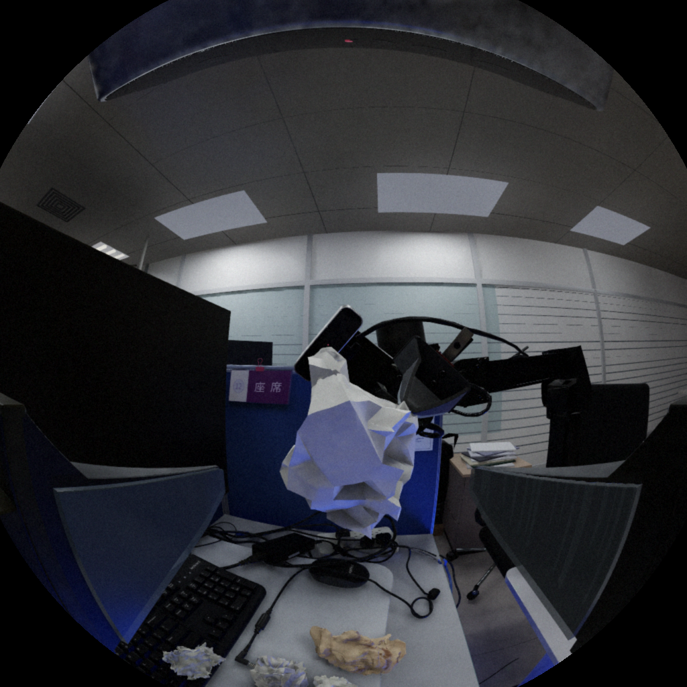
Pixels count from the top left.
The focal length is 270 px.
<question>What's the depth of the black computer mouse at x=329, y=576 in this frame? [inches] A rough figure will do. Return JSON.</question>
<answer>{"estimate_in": 13}</answer>
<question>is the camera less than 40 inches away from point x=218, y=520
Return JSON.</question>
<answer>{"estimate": true}</answer>
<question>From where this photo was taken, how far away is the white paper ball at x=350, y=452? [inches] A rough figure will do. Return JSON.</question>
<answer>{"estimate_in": 4}</answer>
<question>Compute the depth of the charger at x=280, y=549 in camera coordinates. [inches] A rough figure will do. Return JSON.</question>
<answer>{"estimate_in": 16}</answer>
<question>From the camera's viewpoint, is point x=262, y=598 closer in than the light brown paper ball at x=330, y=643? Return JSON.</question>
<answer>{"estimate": false}</answer>
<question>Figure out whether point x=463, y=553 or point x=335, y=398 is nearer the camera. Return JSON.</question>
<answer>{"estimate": "point x=335, y=398"}</answer>
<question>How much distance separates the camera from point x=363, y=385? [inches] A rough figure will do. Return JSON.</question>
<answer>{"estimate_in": 10}</answer>
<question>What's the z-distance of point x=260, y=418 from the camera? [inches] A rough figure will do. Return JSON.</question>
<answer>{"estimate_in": 26}</answer>
